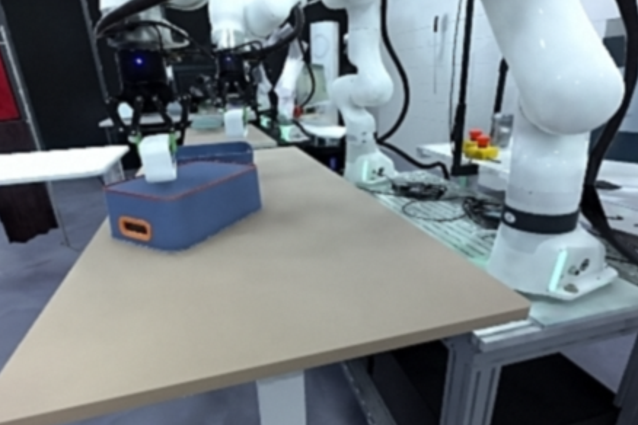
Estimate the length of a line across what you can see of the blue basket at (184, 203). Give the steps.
Physical size ≈ 29.4 cm
Edge pixels: (110, 227), (259, 185)
Size in pixels = sqrt((259 - 110)^2 + (227 - 185)^2) = 155 px
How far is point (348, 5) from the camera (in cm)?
118.3
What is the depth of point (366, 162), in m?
1.347
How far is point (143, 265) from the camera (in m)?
0.566
